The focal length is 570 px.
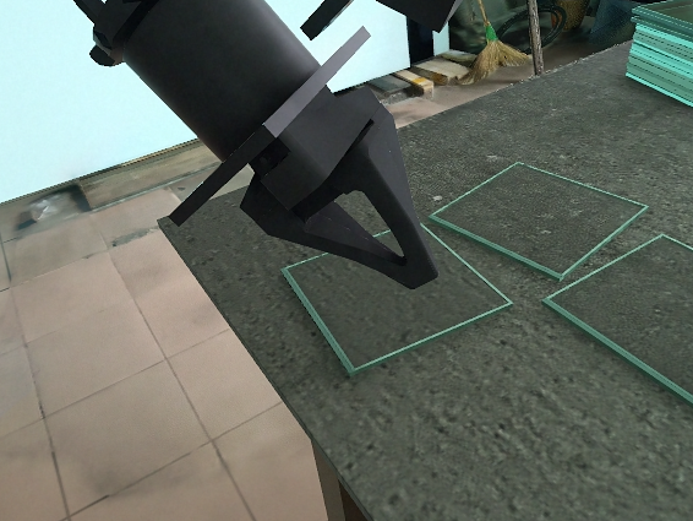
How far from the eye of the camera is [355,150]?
0.689ft

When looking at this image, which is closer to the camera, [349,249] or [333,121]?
[333,121]

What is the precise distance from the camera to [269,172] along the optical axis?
19.3 centimetres

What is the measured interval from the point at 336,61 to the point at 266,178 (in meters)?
0.06

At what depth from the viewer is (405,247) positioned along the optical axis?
248mm

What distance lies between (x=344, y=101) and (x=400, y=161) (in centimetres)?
3.6

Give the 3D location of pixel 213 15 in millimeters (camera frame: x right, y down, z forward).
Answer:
(-47, -86, 202)

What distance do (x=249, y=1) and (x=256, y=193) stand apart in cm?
7.3

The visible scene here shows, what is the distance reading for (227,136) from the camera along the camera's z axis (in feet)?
0.71

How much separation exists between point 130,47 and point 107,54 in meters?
0.03

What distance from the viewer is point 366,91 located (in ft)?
0.78

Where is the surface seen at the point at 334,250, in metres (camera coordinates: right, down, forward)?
(-0.005, -0.005, 0.257)

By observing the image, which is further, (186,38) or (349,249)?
(349,249)

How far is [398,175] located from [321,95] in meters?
0.04

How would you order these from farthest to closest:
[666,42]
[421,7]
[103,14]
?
[666,42] > [103,14] > [421,7]

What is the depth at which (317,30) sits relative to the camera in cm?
19.9

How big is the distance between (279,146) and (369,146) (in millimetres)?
38

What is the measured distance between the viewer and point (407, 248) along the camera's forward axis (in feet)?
0.82

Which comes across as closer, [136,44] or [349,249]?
[136,44]

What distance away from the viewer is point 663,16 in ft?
1.64

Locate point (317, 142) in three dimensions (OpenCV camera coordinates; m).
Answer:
(-0.010, -0.041, 0.198)

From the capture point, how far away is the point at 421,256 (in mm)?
251

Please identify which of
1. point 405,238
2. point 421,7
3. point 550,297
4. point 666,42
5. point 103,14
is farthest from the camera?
point 666,42
